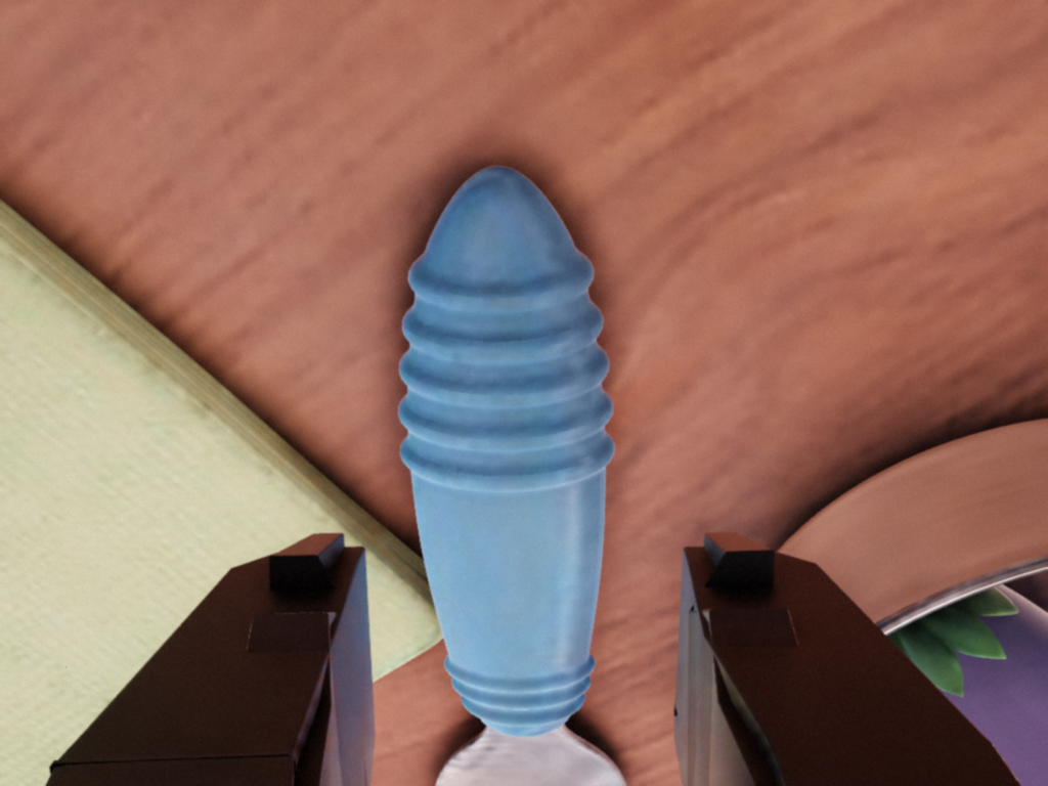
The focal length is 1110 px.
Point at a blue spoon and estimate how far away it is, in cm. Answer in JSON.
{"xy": [491, 274], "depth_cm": 11.5}
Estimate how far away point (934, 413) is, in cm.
13.9
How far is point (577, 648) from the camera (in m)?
0.142
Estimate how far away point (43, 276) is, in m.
0.119
